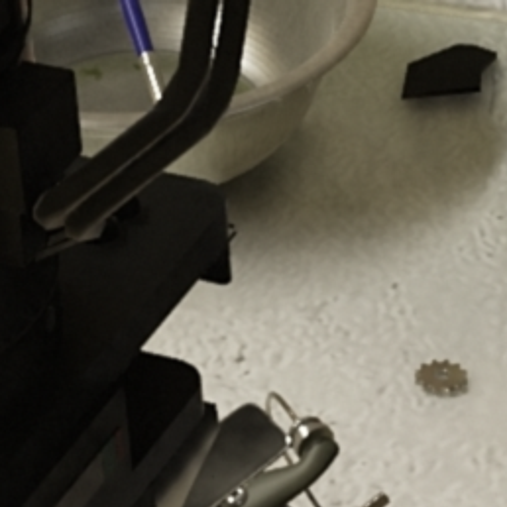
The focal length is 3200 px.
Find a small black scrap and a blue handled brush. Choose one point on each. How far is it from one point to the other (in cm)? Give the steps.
Small black scrap: at (421, 83), depth ≈ 92.3 cm
Blue handled brush: at (128, 12), depth ≈ 91.2 cm
Offset across the image ≈ 8.7 cm
Depth offset = 92.3 - 91.2 = 1.1 cm
Total distance = sqrt(offset across the image^2 + depth offset^2) = sqrt(8.7^2 + 1.1^2) = 8.8 cm
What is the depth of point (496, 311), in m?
0.843
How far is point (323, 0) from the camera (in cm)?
90.9
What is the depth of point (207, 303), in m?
0.857
